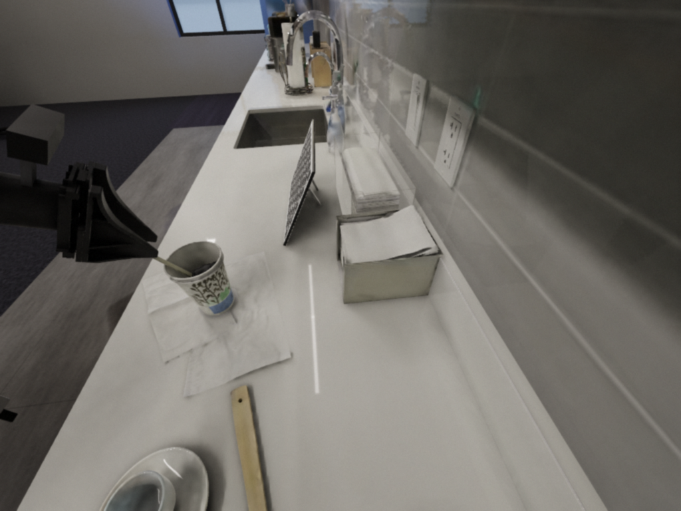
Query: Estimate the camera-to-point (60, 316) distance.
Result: 60.1 inches
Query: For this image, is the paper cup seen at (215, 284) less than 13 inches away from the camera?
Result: no
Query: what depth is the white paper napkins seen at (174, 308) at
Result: 20.0 inches
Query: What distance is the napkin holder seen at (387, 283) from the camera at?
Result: 19.1 inches
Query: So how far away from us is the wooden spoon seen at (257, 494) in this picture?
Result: 12.3 inches
